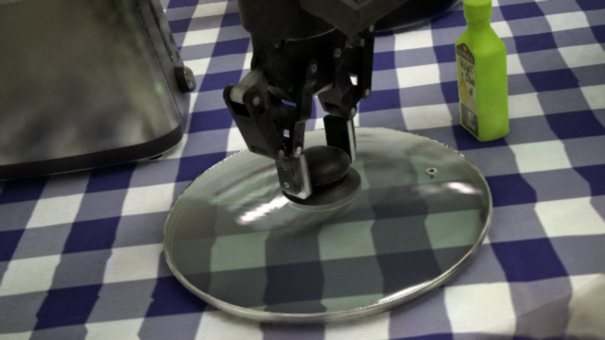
How much greater is the camera distance to the spot at pixel <87, 144> than to the spot at pixel <189, 294>?
=> Approximately 145 mm.
How much greater is the camera distance to the spot at pixel <597, 95> than to the spot at pixel <251, 108>?
=> Approximately 222 mm.
How much greater is the camera distance to the spot at pixel <174, 47> than to the green bottle at <478, 65>?
=> Approximately 134 mm.
hey which is further back, the spot at pixel <350, 130> or the spot at pixel <218, 136>
=> The spot at pixel <218, 136>.
Please compute the straight-line distance between the spot at pixel <350, 130> and the spot at pixel <597, 95>.
=> Approximately 264 mm.
How far is the spot at pixel <87, 144> located from the green bottle at <478, 65>?
=> Approximately 338 mm.
Estimate the true distance between the spot at pixel <218, 136> and the spot at pixel <174, 47>.
=> Approximately 99 mm.
Tell me the distance between the spot at pixel <251, 108> and the spot at pixel <189, 294>.
=> Approximately 148 mm.
